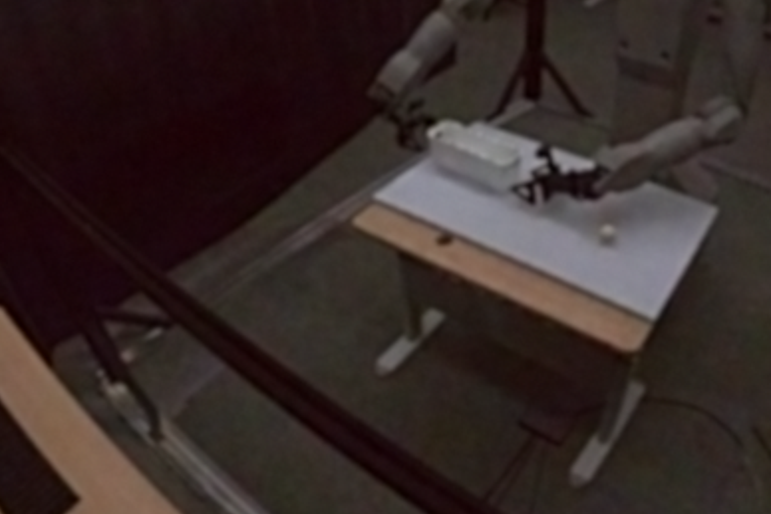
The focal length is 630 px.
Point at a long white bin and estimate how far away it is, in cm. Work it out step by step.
Location: (473, 161)
Opposite edges: (429, 138), (518, 173)
Apparent size = sqrt((518 - 429)^2 + (173 - 138)^2) = 96 px
Actual size: about 27.2 cm
Depth = focal length * actual size / apparent size = 630 * 27.2 / 96 = 178.5 cm
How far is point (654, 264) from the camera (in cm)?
144.4
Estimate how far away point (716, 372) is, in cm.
193.8
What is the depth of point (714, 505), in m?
1.57
